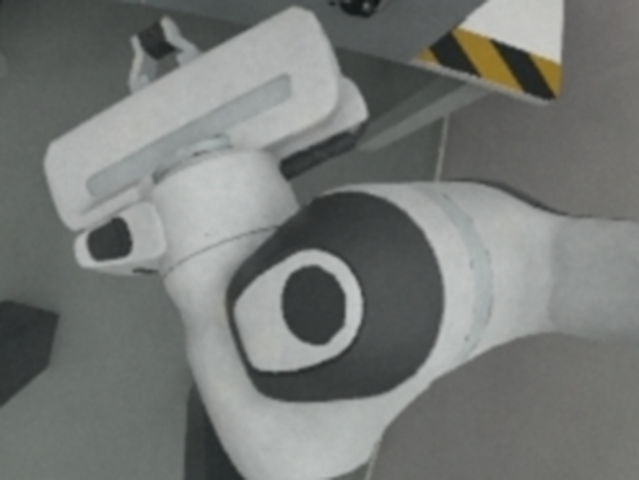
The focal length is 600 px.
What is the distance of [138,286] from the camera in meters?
1.402

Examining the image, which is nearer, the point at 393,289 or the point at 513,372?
the point at 393,289

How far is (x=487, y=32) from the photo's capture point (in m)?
0.750

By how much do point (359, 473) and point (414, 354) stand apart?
4.527 ft

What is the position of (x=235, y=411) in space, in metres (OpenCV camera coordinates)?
(-0.040, 0.086, 0.290)

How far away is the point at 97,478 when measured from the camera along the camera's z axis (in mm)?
1378

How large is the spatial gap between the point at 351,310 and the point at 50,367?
134.4 centimetres

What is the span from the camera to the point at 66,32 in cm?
136.3

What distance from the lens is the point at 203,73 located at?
342mm

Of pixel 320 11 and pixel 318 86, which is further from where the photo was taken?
pixel 320 11

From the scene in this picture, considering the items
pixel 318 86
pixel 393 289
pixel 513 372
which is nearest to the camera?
pixel 393 289

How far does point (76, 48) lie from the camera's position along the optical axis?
1369 mm

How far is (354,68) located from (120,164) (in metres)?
1.247

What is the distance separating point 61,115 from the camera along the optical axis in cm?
136.2

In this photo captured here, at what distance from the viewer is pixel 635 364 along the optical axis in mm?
678

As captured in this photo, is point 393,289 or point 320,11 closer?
point 393,289

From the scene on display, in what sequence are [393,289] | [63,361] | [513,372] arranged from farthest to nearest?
[63,361], [513,372], [393,289]

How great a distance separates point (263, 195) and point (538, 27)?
626mm

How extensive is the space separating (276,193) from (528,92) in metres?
0.562

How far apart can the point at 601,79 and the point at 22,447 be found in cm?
150.6

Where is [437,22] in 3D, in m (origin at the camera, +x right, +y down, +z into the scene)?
(0.126, -0.217, 0.577)

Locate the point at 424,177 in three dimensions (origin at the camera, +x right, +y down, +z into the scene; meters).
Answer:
(0.275, -0.159, 1.547)

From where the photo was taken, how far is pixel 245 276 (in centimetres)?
26.1
